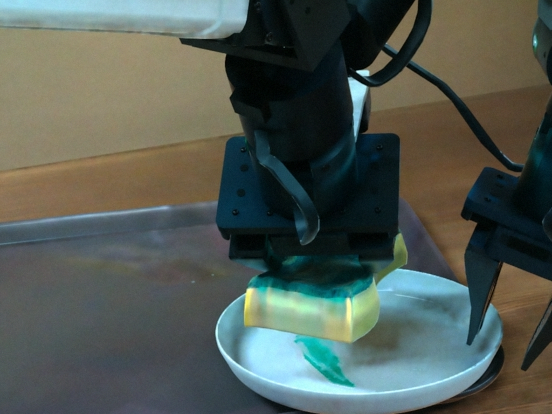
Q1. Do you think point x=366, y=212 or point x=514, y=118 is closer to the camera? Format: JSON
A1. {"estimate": "point x=366, y=212"}

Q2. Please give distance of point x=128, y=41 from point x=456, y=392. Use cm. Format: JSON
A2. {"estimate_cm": 51.4}

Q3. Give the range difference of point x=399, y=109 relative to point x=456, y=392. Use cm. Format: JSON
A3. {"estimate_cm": 48.3}

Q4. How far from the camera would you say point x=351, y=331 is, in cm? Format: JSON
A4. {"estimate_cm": 60.4}

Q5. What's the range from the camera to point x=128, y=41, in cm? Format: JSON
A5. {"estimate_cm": 98.6}

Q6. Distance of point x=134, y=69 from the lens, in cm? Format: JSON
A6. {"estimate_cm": 100.0}

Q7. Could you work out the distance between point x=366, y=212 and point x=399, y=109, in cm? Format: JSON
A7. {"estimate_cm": 54.4}

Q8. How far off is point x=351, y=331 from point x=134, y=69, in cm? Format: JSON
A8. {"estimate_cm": 47.8}

